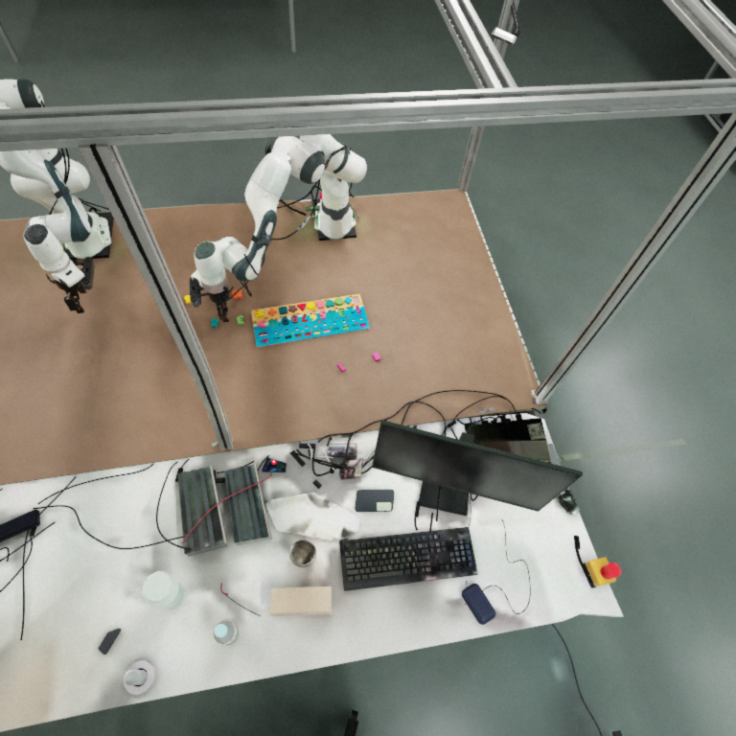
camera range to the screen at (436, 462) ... 4.8 feet
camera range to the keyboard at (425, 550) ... 5.3 feet
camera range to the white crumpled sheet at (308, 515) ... 5.5 feet
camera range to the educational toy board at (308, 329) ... 6.7 feet
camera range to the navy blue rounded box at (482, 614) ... 5.0 feet
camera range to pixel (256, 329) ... 6.6 feet
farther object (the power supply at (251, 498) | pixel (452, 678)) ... pixel (452, 678)
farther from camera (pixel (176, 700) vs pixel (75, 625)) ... pixel (176, 700)
